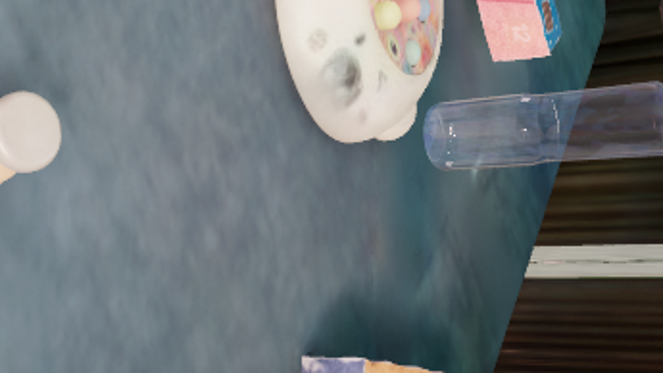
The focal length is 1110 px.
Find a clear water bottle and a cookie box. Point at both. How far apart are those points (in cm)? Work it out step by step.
Clear water bottle: pixel (567, 125), depth ≈ 92.2 cm
Cookie box: pixel (527, 14), depth ≈ 98.7 cm
Gap in the image plane ≈ 9.9 cm
Depth gap = 98.7 − 92.2 = 6.5 cm
Straight-line distance = √(gap in the image plane² + depth gap²) = √(9.9² + 6.5²) = 11.8 cm
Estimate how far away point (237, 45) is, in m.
0.747
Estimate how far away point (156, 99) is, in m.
0.664
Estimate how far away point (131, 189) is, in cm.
63.6
